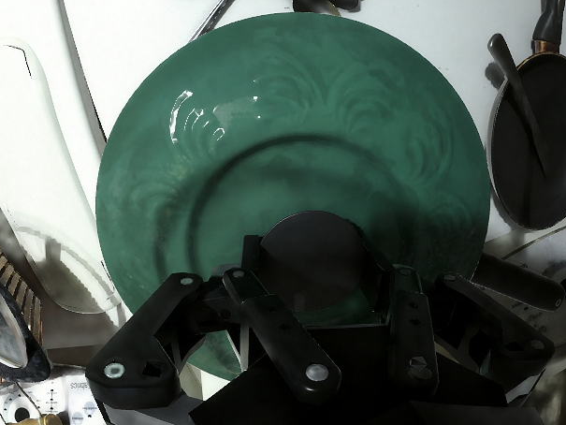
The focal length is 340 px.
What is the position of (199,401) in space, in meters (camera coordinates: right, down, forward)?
(-0.020, 0.047, 0.072)

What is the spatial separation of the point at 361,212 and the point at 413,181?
0.031 meters

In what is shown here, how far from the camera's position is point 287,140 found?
0.502 feet

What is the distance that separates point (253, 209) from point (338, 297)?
6.1 centimetres

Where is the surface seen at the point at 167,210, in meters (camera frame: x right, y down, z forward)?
(-0.057, -0.001, 0.159)

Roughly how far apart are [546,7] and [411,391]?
40.0 centimetres

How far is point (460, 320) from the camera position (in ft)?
0.391

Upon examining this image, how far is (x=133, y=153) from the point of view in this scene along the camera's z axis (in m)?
0.157

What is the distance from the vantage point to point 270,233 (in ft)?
0.489

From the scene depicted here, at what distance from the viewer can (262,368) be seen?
0.260 feet

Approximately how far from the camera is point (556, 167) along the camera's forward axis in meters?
0.334

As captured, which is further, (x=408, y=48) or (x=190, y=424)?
(x=408, y=48)

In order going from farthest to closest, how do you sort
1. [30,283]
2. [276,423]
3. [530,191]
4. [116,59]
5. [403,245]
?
[530,191]
[30,283]
[116,59]
[403,245]
[276,423]

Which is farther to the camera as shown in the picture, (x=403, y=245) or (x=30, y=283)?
(x=30, y=283)

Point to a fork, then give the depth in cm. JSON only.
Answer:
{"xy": [204, 27], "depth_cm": 25.3}

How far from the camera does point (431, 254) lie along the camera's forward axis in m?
0.173

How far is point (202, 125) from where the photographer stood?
0.485 ft

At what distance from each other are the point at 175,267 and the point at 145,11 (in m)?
0.233
